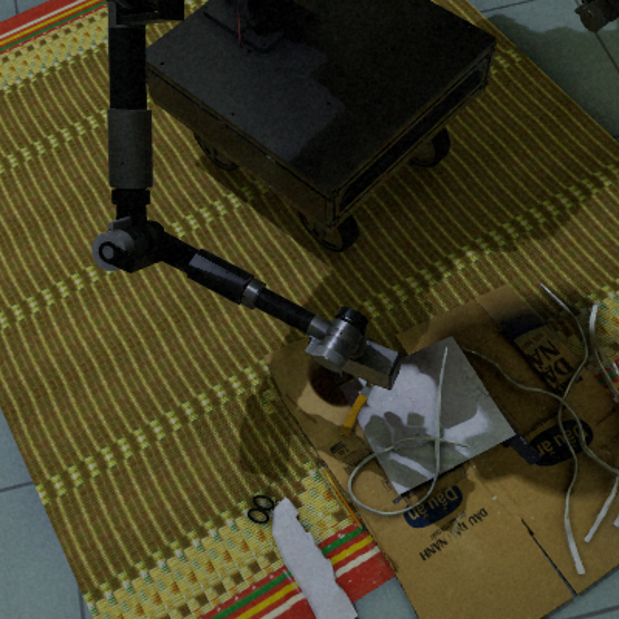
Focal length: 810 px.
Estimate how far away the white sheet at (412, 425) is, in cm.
172.1
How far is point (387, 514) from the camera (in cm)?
154.6
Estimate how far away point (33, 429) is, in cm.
171.3
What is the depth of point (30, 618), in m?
1.53
